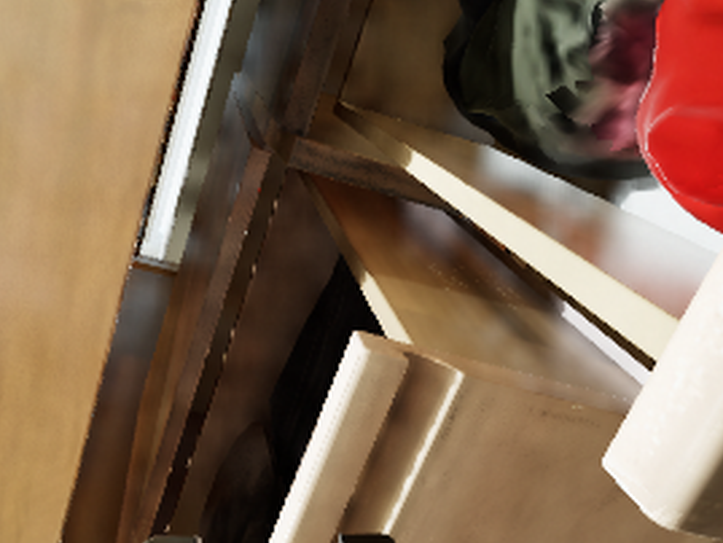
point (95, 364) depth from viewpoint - 36.5 cm
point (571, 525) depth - 32.8 cm
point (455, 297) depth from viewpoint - 41.6 cm
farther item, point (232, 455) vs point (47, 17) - point (232, 455)
